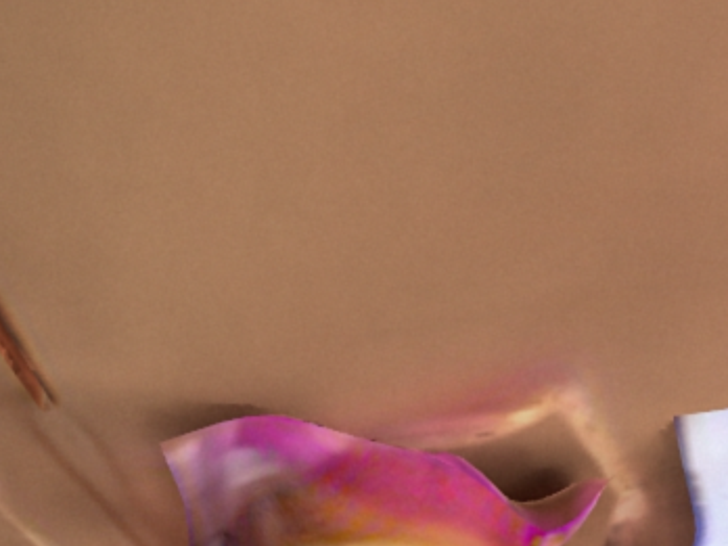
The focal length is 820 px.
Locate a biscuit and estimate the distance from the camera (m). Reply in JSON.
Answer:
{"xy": [304, 542], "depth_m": 0.105}

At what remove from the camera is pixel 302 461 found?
4.23 inches

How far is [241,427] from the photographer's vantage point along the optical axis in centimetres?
10.0

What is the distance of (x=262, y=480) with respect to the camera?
0.109 m

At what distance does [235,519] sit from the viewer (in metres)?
0.110

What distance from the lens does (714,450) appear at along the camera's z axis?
109 millimetres

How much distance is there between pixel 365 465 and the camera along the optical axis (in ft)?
0.352

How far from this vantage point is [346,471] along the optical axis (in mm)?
107

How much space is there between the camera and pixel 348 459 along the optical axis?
10.7 cm
